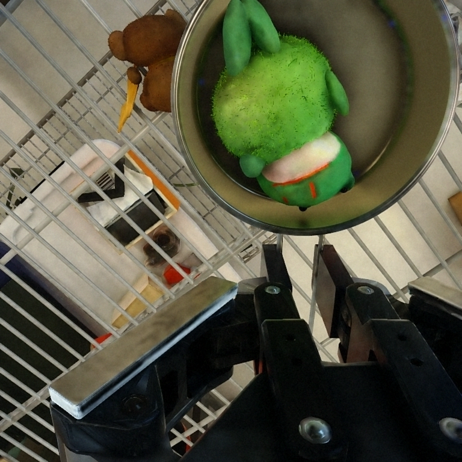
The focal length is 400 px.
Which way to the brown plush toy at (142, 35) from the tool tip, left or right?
left
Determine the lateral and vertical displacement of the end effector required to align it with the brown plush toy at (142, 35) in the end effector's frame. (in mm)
left by 76; up by 96
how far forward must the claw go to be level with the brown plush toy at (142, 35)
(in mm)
89
